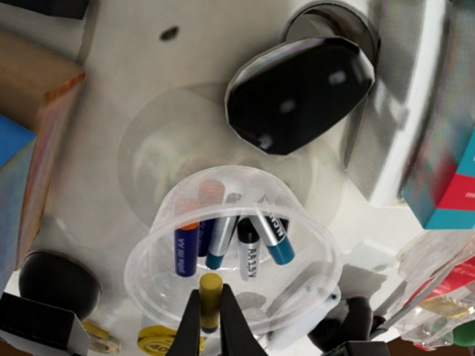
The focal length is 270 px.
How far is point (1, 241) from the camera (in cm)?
8.1
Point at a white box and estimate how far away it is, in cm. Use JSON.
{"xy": [408, 99], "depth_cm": 7.4}
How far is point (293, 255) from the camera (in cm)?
13.8
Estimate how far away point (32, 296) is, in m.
0.15
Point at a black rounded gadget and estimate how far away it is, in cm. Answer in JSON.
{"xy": [290, 98], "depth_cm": 9.6}
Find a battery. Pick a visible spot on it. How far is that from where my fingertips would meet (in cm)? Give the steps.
Where the fingertips would meet: pixel (210, 293), depth ≈ 11.3 cm
Battery: pixel (189, 234), depth ≈ 12.8 cm
Ahead = object depth - fingertip depth = 12.8 - 11.3 = 1.5 cm
Right of the fingertips ≈ -1.0 cm
Down from the fingertips ≈ -2.5 cm
Straight-line distance = √(ahead² + right² + down²) = √(1.5² + (-1.0)² + (-2.5)²) = 3.1 cm
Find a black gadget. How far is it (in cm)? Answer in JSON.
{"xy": [58, 338], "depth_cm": 12.8}
